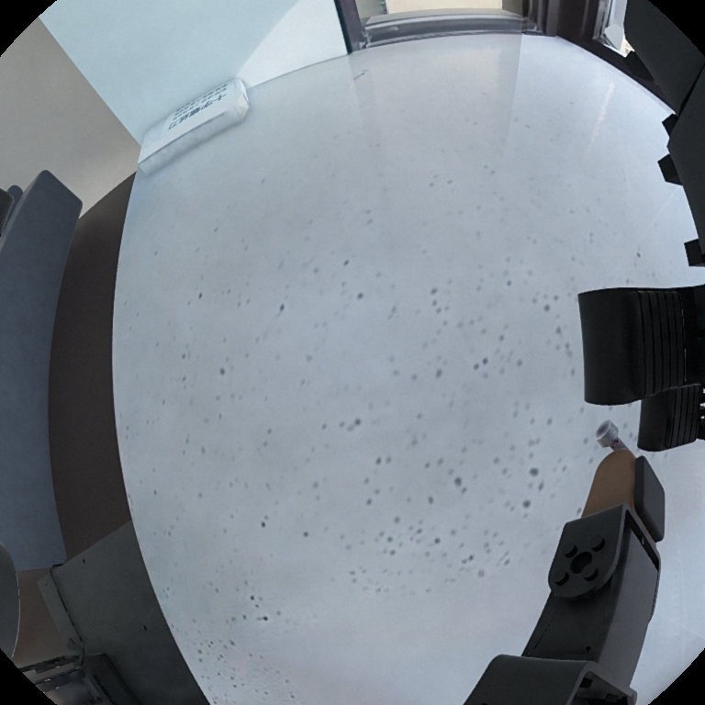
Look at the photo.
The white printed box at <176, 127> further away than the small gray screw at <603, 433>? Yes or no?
Yes
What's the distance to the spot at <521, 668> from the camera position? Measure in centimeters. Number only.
3.3
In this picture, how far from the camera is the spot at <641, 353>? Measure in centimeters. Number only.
4.3
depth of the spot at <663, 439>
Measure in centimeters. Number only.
6.7
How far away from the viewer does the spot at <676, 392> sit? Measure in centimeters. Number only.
6.5
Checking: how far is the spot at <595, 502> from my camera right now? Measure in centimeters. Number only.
6.7
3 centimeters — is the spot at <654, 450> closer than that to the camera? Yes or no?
No
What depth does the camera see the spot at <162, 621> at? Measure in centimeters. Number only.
26.7
